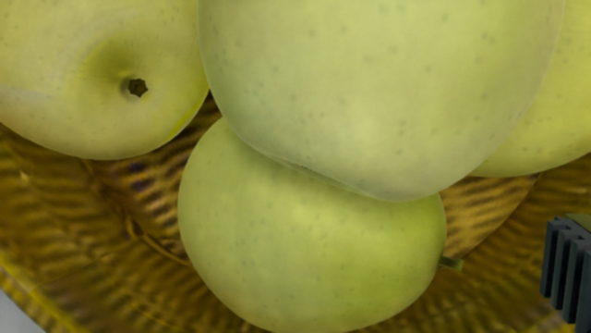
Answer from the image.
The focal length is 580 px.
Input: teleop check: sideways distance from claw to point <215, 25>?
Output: 0.8 cm to the left
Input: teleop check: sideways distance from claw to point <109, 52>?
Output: 4.4 cm to the left
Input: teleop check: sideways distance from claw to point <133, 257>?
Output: 5.2 cm to the left
